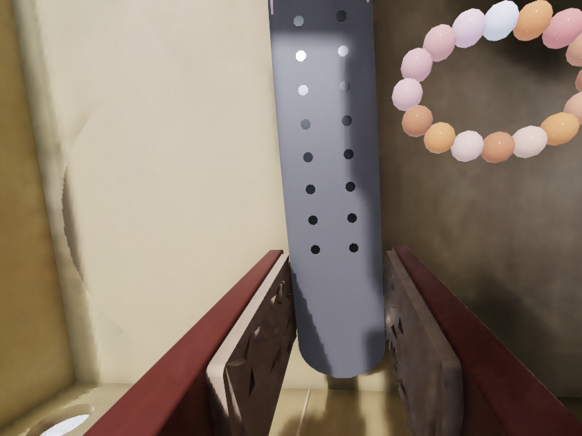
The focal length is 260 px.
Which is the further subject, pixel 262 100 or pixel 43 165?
pixel 43 165

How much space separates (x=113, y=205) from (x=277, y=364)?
99 millimetres

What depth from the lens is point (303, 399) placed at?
94 mm

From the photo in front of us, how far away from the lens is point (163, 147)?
109 mm

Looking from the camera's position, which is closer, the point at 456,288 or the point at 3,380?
the point at 456,288

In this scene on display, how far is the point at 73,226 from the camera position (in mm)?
123

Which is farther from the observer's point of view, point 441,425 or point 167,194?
point 167,194

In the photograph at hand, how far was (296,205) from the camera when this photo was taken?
0.061m

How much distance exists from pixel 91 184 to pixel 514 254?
0.159m

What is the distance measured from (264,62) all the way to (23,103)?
96 mm

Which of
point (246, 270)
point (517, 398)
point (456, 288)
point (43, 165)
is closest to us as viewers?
point (517, 398)

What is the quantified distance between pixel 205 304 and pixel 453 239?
0.316ft

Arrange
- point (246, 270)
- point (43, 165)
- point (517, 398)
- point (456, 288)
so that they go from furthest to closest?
point (43, 165)
point (246, 270)
point (456, 288)
point (517, 398)

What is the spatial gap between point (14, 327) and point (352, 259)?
12.9 centimetres

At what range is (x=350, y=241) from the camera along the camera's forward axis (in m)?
0.059

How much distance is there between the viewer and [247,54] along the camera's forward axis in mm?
97

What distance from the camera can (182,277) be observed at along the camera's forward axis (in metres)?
0.111

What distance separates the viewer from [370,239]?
0.188ft

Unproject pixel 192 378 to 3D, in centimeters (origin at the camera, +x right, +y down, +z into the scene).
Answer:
(-0.9, 1.7, 2.8)

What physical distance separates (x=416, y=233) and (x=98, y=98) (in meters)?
0.127

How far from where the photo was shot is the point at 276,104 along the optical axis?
60 mm

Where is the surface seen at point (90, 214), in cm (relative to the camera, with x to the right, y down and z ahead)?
(-7.6, -0.1, 12.0)

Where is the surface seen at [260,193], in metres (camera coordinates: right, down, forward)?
(-0.009, -0.008, 0.099)
